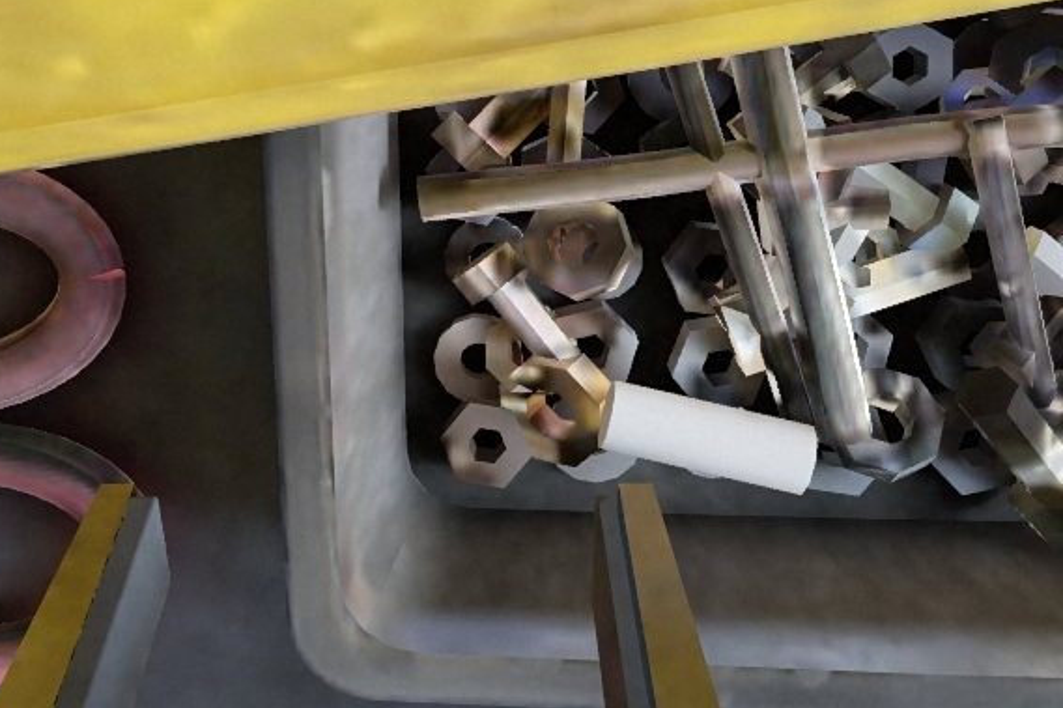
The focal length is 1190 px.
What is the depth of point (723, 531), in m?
0.23
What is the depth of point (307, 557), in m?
0.19
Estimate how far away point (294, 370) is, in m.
0.19
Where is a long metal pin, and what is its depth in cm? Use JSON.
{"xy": [669, 172], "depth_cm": 20.4}
